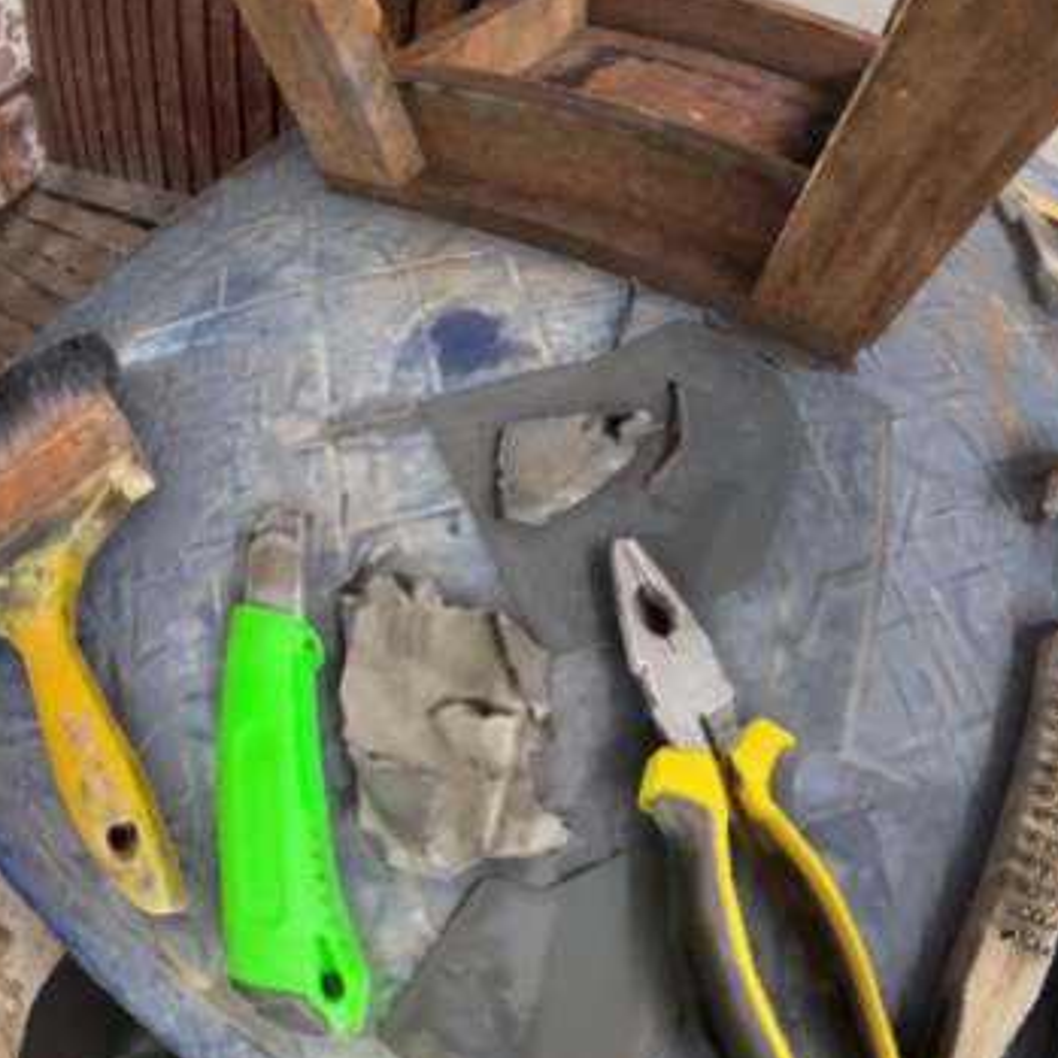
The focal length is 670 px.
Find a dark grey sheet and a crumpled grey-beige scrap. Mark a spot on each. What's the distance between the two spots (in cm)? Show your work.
Dark grey sheet: at (723, 477), depth: about 22.7 cm
Crumpled grey-beige scrap: at (428, 768), depth: about 17.7 cm
Difference across the image: about 12.6 cm
Depth difference = 22.7 - 17.7 = 5.0 cm
Total distance = sqrt(difference across the image^2 + depth difference^2) = sqrt(12.6^2 + 5.0^2) = 13.6 cm
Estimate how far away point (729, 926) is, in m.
0.149
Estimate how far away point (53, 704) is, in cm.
16.3
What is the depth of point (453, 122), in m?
0.252
